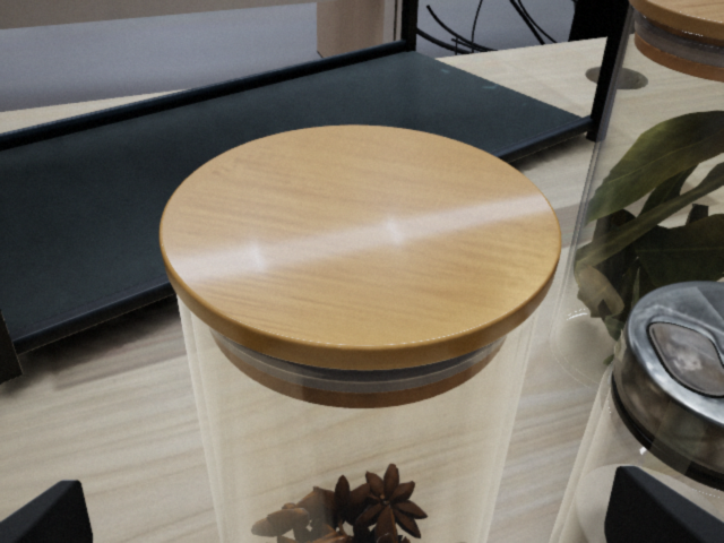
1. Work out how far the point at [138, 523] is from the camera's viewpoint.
25 cm.
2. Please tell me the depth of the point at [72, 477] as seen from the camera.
26 cm.
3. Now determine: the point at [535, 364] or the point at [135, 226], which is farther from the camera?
The point at [135, 226].
